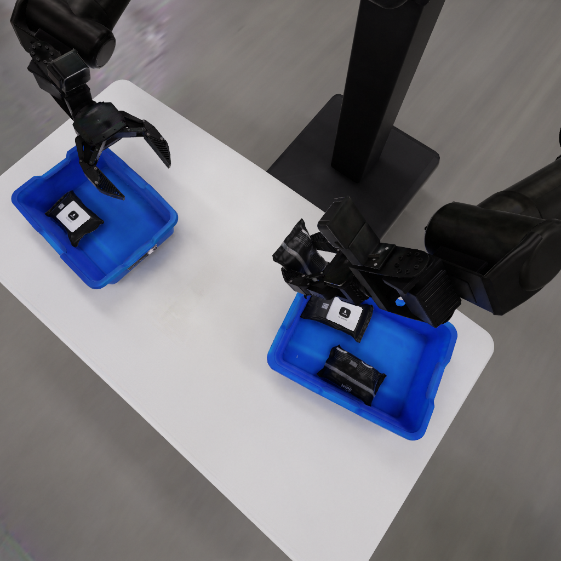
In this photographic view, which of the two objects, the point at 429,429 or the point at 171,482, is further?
the point at 171,482

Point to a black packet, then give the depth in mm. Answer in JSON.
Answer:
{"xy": [66, 215], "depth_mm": 744}

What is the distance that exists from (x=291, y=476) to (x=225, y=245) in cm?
51.1

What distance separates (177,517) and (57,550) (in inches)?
18.30

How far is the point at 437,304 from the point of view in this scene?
0.360 metres

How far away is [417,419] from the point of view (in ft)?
1.949

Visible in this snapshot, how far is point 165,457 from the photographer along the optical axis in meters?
1.313

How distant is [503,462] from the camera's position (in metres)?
1.304

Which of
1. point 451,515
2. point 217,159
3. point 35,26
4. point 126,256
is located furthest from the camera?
point 451,515

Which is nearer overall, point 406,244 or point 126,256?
point 126,256

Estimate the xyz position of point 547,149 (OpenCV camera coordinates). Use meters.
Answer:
(1.446, -0.707, 1.728)

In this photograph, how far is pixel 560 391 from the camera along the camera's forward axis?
4.529 feet

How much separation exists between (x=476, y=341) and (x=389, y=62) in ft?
2.315

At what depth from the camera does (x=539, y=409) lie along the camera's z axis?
4.462 feet

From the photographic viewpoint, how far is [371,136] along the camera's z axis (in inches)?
41.70

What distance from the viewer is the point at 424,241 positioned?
15.73 inches

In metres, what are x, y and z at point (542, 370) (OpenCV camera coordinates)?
(1.152, 0.394, 1.406)

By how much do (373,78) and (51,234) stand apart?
89.4 centimetres
